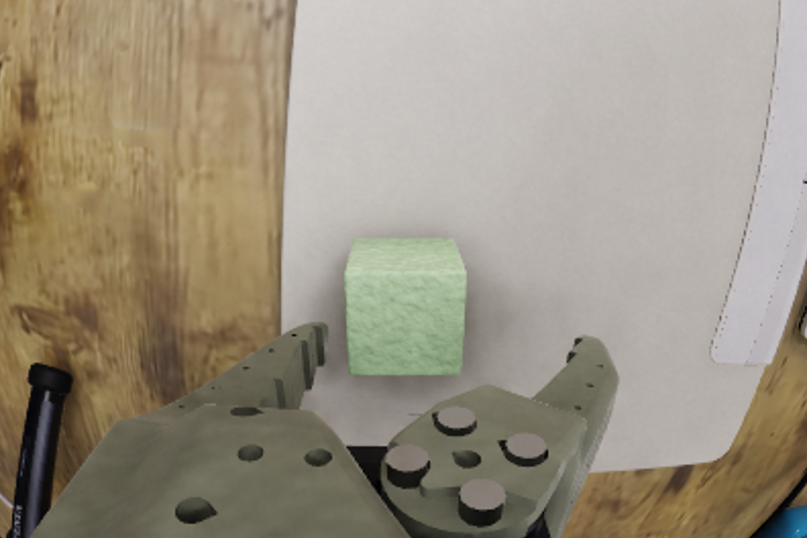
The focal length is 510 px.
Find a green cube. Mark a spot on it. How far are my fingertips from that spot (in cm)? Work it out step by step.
Where the fingertips would meet: pixel (385, 329), depth ≈ 13.9 cm
Green cube: pixel (392, 331), depth ≈ 14.2 cm
Ahead = object depth - fingertip depth = 14.2 - 13.9 = 0.3 cm
Right of the fingertips ≈ 0.2 cm
Down from the fingertips ≈ 0.1 cm
Distance = √(ahead² + right² + down²) = √(0.3² + 0.2² + 0.1²) = 0.4 cm
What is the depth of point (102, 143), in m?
0.169
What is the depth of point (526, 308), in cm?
17.7
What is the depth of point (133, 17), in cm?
15.6
